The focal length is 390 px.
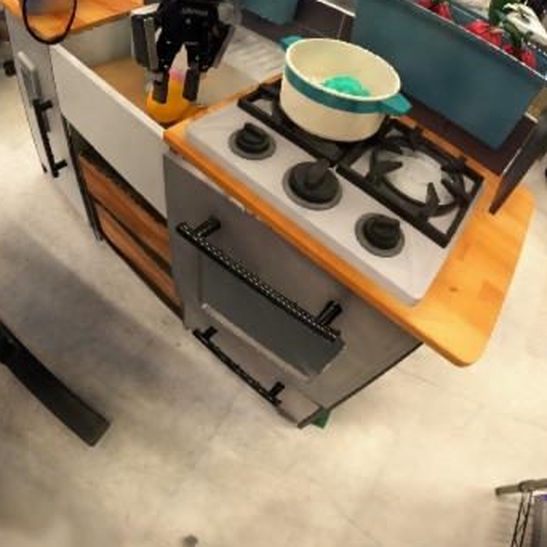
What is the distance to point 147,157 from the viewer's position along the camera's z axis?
0.457 m

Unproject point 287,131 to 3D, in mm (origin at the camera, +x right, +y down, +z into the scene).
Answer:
(14, -148, 389)

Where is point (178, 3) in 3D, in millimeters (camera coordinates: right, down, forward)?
(-105, -278, 331)

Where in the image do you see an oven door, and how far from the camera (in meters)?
(341,355), 0.461 meters

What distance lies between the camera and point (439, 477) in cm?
77.9

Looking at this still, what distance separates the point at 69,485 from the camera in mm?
653

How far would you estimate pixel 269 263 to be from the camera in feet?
1.358

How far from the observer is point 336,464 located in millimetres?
777

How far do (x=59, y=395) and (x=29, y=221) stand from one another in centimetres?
51.1

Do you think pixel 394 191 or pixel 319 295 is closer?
pixel 394 191

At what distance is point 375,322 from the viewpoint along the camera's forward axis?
1.224ft

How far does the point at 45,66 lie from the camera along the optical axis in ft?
1.777

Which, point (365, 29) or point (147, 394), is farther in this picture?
point (147, 394)

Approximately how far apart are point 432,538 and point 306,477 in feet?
1.096

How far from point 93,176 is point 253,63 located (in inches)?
15.42

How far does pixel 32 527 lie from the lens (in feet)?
1.915

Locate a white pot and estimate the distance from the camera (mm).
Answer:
(306, 61), 393 mm

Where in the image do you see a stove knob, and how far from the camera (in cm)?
[314,181], 33.9 cm

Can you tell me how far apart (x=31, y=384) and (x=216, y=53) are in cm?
74.3

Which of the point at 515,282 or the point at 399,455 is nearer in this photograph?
the point at 399,455
